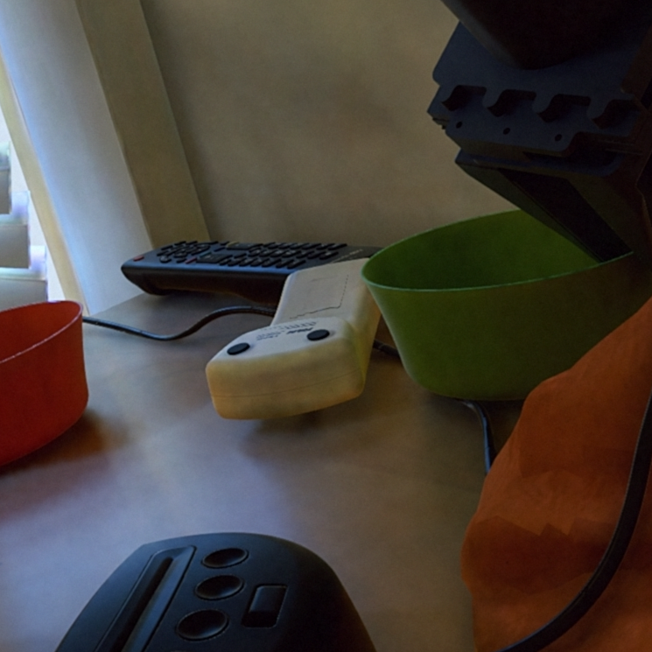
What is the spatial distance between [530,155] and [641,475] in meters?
0.131

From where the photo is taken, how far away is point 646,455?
0.260 m

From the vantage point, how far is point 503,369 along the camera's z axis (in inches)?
16.27

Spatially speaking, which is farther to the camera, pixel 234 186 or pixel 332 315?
pixel 234 186

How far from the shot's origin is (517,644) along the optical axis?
0.260m

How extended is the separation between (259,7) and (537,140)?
1.403 feet

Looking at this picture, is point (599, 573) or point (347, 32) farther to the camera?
point (347, 32)

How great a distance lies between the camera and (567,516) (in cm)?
27.6

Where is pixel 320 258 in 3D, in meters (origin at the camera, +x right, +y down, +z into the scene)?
(-0.003, -0.035, 0.619)

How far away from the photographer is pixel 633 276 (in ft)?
1.336

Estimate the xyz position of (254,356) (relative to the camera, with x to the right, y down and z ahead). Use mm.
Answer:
(-28, 12, 458)

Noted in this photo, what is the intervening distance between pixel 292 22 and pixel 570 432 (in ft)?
1.586

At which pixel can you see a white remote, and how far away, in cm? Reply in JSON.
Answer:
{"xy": [304, 371], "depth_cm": 45.1}

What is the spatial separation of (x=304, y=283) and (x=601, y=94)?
24.5 cm

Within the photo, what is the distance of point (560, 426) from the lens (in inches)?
11.44

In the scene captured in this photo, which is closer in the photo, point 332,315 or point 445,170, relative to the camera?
point 332,315

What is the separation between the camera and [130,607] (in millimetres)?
266

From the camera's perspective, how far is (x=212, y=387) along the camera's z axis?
46.6 centimetres
